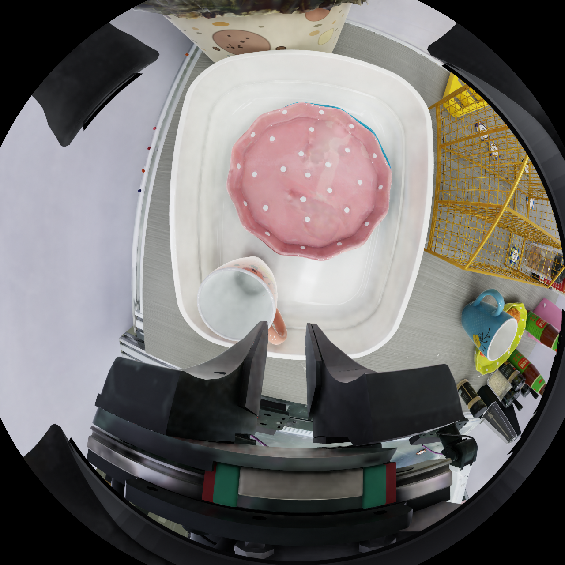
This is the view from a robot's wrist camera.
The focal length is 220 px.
Looking at the blue mug located at (477, 314) and the small dark spice jar located at (505, 369), the one further back is the small dark spice jar.
As the crow flies, the blue mug located at (477, 314) to the spot at (397, 296) is 20 cm.
Seen from the camera, the orange-pink mug located at (234, 300) lies at a depth of 28 cm.
Measured point to point, the gold wire rack located at (429, 247) and the small dark spice jar located at (505, 369) are 48 cm apart.
